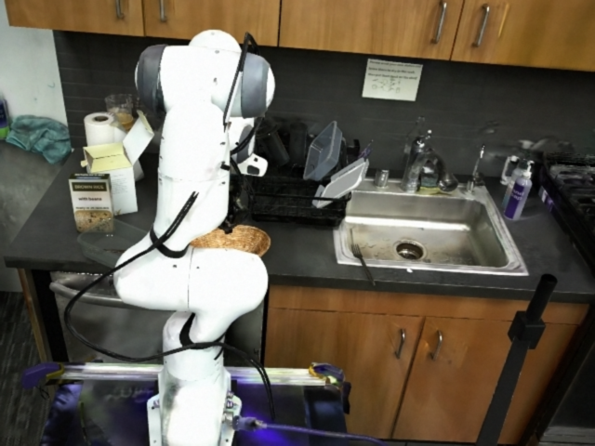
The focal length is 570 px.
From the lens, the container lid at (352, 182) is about 1.64m away.
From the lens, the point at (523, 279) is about 1.60m away.
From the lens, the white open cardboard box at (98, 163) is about 1.62m away.
